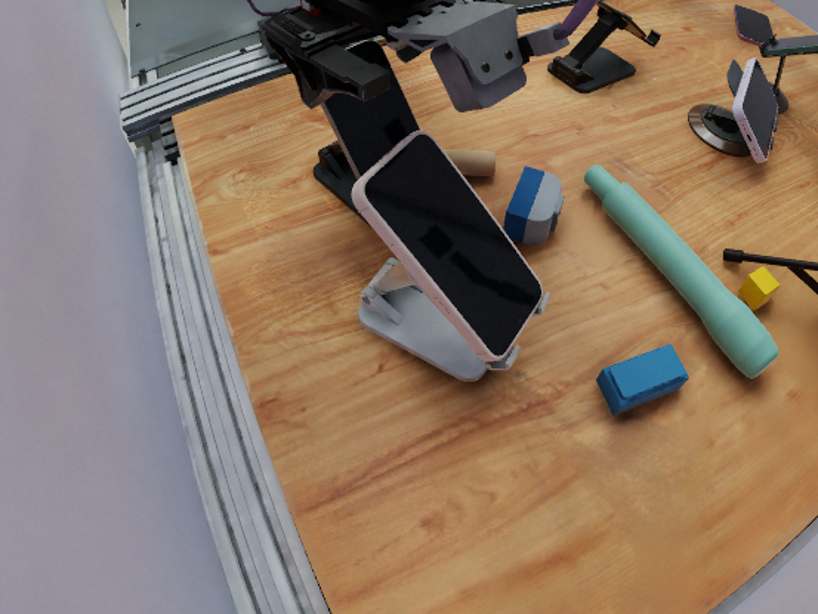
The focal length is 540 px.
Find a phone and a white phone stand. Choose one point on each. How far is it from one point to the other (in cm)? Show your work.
Phone: at (747, 108), depth ~ 46.8 cm
White phone stand: at (392, 293), depth ~ 43.9 cm
Offset in the image plane ~ 42.5 cm
Depth offset = 46.8 - 43.9 = 2.9 cm
Straight-line distance = sqrt(offset in the image plane**2 + depth offset**2) = sqrt(42.5**2 + 2.9**2) = 42.6 cm
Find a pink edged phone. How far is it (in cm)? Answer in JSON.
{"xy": [457, 231], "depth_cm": 34.1}
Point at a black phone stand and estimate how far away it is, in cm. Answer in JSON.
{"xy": [577, 70], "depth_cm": 58.2}
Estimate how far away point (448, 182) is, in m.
0.343
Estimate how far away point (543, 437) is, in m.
0.367
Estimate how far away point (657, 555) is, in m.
0.308
